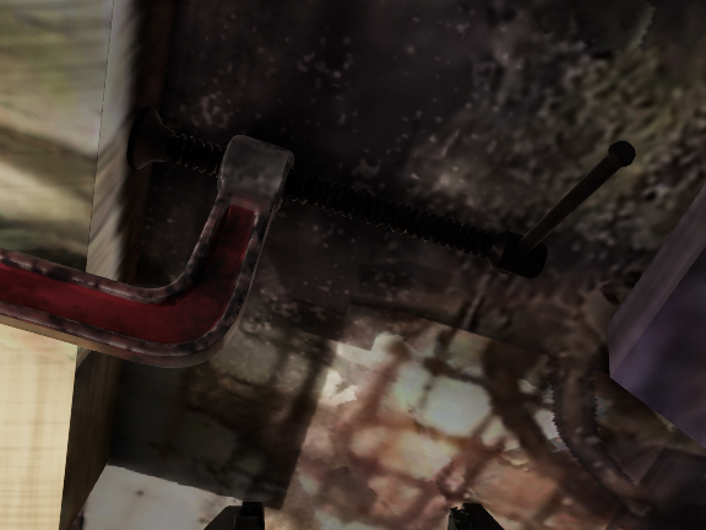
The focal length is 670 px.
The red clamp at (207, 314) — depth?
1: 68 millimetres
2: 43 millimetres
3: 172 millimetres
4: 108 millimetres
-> 3
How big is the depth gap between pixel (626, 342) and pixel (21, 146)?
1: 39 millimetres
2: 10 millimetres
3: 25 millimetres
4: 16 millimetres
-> 1
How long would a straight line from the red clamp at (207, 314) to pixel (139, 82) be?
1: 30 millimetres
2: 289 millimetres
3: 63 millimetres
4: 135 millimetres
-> 3
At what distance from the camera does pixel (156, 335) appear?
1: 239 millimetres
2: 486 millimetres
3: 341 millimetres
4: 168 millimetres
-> 4
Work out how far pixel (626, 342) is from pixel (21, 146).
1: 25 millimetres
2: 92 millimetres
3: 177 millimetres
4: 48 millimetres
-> 3
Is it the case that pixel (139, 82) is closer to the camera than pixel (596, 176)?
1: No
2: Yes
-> 1
